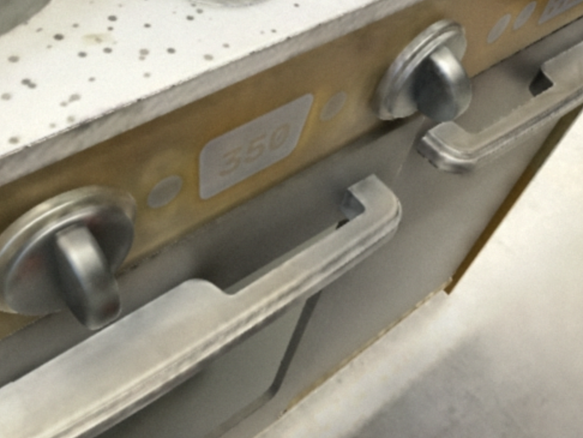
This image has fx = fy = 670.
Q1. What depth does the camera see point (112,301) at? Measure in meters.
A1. 0.210

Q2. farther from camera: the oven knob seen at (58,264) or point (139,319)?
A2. point (139,319)

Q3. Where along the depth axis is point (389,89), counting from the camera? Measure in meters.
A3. 0.309

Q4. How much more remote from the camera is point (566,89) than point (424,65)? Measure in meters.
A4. 0.167

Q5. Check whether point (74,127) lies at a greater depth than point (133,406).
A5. nope

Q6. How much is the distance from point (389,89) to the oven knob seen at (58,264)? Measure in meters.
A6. 0.171

